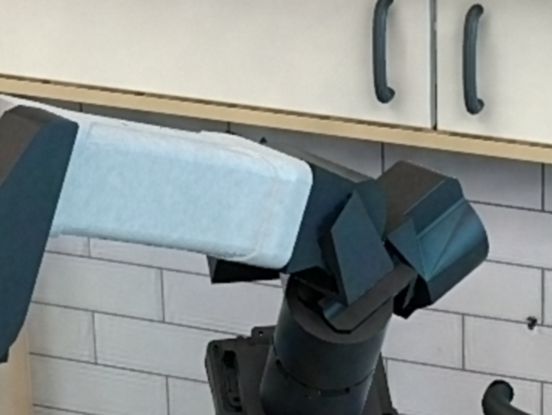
[INFO] distance camera to the spot at pixel (365, 369) (m): 1.73
[INFO] distance camera to the spot at pixel (99, 319) (m): 2.06
[INFO] shallower of the spot at pixel (422, 331) and the spot at pixel (355, 304): spot at pixel (355, 304)
[INFO] lens-to-spot at pixel (467, 228) distance (m): 1.75
[INFO] Distance (the spot at pixel (467, 228), the spot at pixel (96, 271)) (m): 0.37
[INFO] Euclidean distance the spot at pixel (365, 369) to the spot at pixel (94, 9) (m): 0.30
[INFO] the spot at pixel (96, 271) distance from viewpoint (m): 2.05
